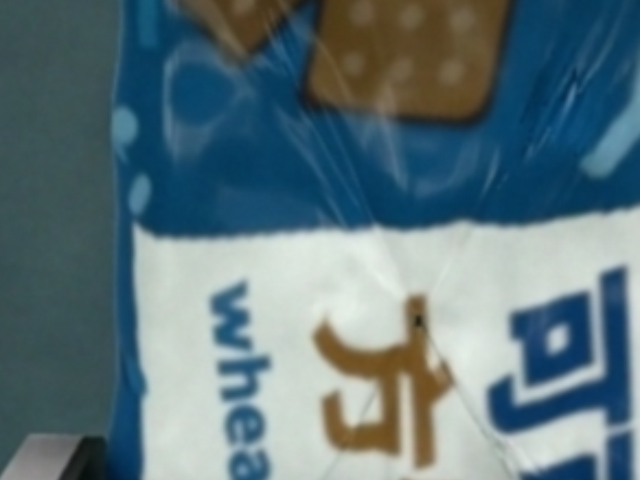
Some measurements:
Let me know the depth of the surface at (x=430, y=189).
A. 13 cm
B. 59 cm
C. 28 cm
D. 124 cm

A. 13 cm

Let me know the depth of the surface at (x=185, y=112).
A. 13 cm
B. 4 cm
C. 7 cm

A. 13 cm

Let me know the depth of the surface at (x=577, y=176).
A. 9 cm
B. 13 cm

B. 13 cm

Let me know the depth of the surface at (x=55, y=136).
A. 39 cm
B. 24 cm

B. 24 cm

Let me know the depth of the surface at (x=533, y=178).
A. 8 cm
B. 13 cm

B. 13 cm

